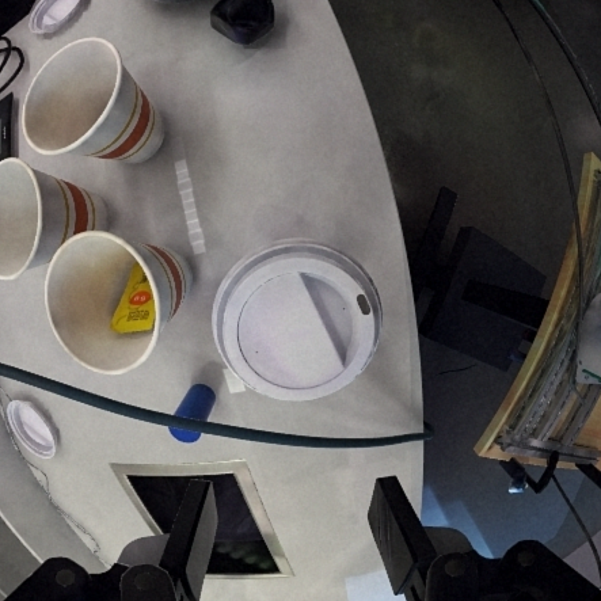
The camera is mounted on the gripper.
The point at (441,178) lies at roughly 1.119 m from the camera.
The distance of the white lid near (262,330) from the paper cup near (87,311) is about 0.145 m.
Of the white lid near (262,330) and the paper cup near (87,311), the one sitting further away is the paper cup.
